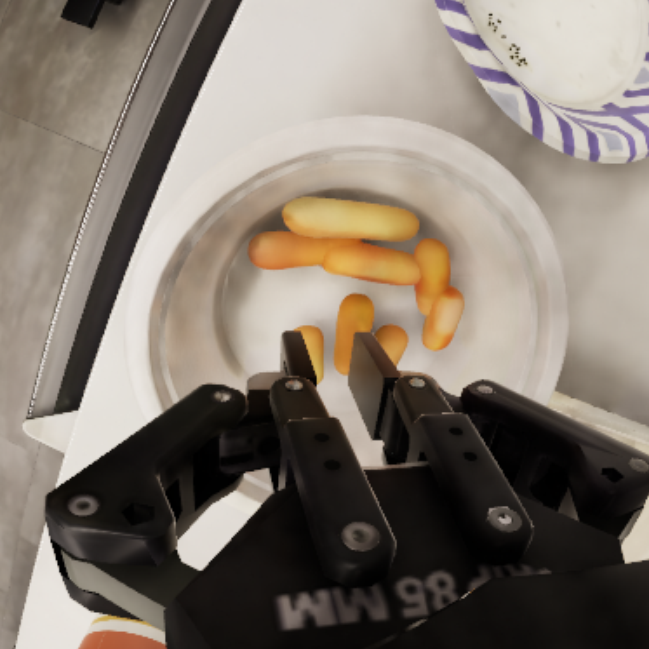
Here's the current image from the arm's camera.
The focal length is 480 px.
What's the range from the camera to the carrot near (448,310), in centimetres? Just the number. 19.3
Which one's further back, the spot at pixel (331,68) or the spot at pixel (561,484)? spot at pixel (331,68)
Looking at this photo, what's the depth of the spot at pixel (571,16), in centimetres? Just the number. 16.7
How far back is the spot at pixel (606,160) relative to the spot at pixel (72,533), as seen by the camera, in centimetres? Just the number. 9.2
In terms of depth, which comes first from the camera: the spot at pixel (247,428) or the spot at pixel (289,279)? spot at pixel (247,428)
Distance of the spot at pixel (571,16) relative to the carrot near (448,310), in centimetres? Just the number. 14.5
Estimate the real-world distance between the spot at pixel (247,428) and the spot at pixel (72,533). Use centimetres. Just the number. 5.3
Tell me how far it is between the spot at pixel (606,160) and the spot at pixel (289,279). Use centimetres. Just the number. 13.9
